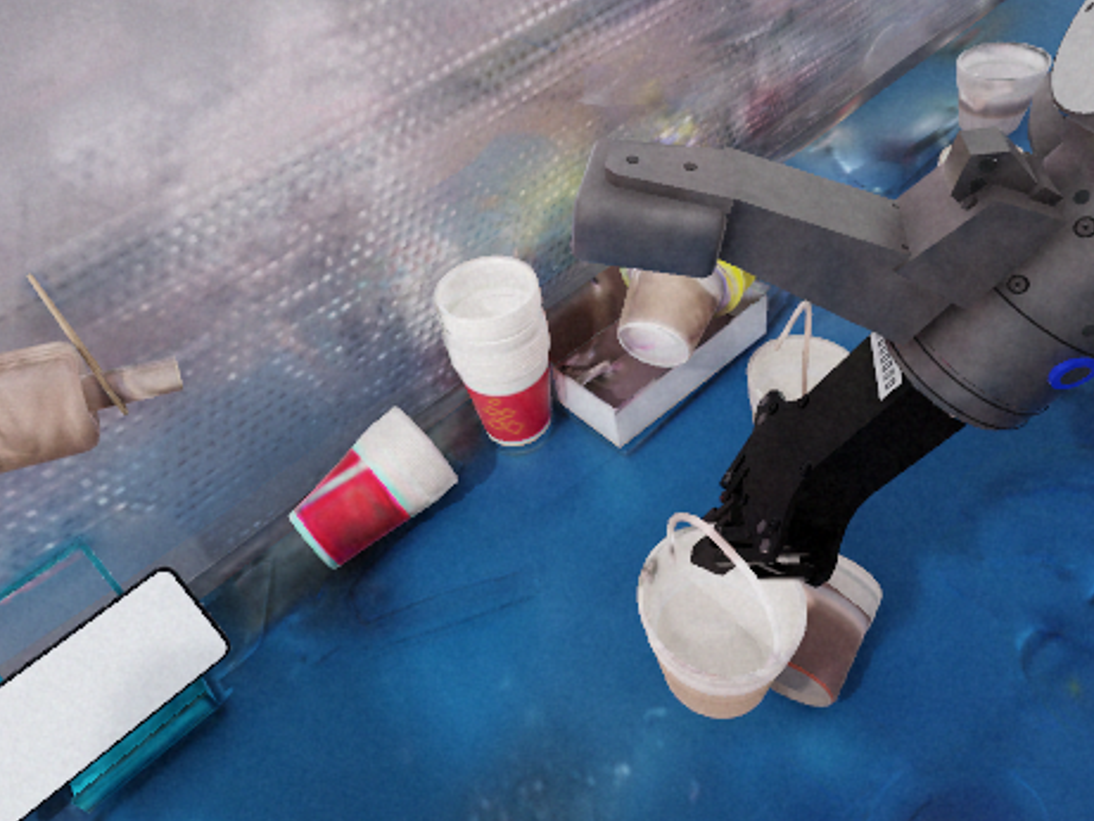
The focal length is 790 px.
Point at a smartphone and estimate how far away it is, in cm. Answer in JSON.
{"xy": [155, 632], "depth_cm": 50.0}
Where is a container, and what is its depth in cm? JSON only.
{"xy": [717, 648], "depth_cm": 39.6}
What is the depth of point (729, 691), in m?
0.329
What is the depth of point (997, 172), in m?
0.220
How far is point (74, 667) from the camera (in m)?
0.481
